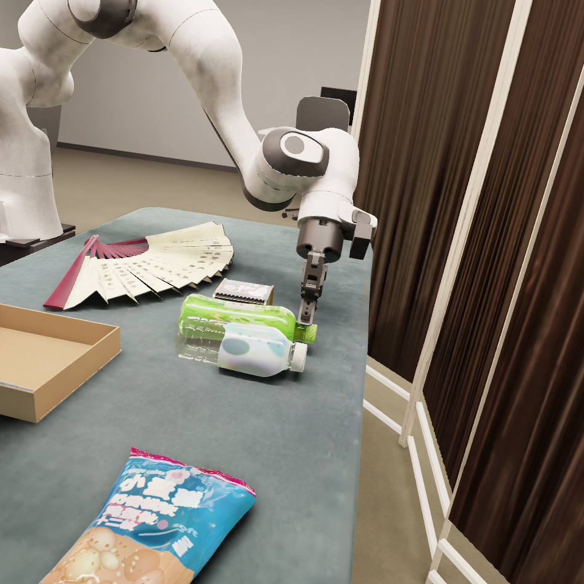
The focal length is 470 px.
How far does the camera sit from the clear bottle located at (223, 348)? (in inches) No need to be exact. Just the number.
25
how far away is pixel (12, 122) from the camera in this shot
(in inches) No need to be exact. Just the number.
37
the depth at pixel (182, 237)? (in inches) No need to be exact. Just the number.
44
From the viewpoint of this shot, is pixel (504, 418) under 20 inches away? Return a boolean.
False
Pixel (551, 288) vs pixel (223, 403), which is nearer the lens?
pixel (223, 403)
